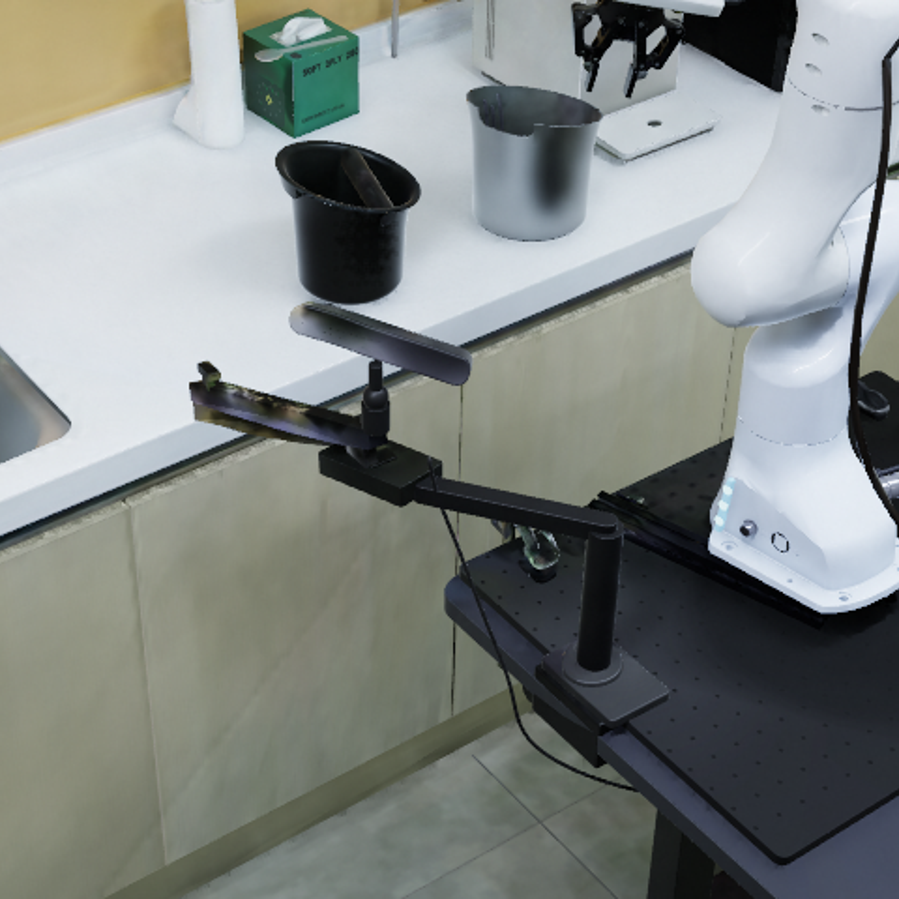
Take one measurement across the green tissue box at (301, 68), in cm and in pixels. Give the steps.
Physical size: about 17.6 cm
Opposite edges: (299, 11), (305, 134)
Apparent size = sqrt((305 - 299)^2 + (134 - 11)^2) = 123 px
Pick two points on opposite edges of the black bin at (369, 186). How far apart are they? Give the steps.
Physical size: about 19.9 cm
Opposite edges: (348, 144), (348, 305)
Apparent size = 305 - 144 = 161 px
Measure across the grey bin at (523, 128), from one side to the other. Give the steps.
Physical size: about 14.8 cm
Opposite edges: (471, 162), (591, 162)
Apparent size = 591 - 471 = 120 px
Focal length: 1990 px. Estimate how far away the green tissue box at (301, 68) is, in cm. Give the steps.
Depth = focal length * physical size / apparent size = 1990 * 17.6 / 123 = 284.7 cm
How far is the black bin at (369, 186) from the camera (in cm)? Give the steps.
Depth = focal length * physical size / apparent size = 1990 * 19.9 / 161 = 246.0 cm
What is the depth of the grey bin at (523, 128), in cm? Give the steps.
Depth = focal length * physical size / apparent size = 1990 * 14.8 / 120 = 245.4 cm
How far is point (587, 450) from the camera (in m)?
2.679
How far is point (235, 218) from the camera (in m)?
2.546
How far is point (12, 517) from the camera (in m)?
2.122
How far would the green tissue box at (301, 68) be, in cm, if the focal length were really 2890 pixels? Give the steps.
Depth = focal length * physical size / apparent size = 2890 * 17.6 / 123 = 413.5 cm
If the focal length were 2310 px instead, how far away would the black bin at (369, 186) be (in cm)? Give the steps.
Depth = focal length * physical size / apparent size = 2310 * 19.9 / 161 = 285.5 cm
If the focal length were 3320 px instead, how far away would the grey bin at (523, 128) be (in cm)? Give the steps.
Depth = focal length * physical size / apparent size = 3320 * 14.8 / 120 = 409.5 cm
